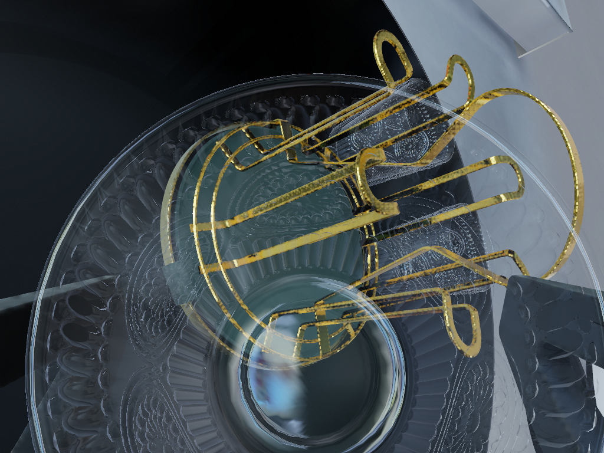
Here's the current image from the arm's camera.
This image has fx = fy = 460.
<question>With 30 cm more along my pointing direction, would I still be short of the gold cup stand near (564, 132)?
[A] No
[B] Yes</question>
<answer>[A] No</answer>
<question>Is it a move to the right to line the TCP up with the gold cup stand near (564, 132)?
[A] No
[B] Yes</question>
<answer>[B] Yes</answer>
